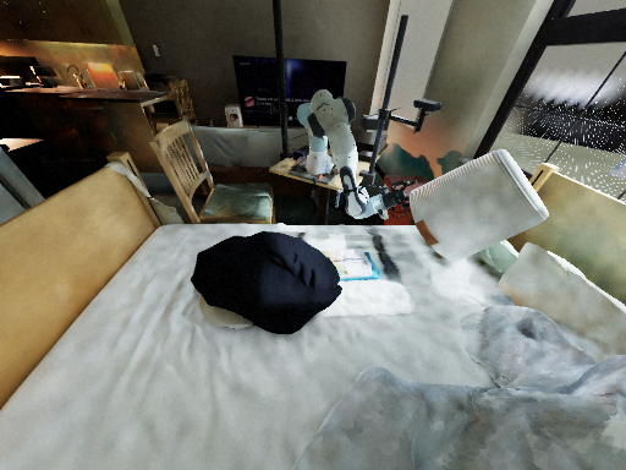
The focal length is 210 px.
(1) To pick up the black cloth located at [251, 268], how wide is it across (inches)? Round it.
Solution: 20
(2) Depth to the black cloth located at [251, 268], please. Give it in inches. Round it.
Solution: 32
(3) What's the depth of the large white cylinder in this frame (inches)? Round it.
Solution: 31
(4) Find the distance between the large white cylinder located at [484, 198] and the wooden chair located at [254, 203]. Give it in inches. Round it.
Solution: 47
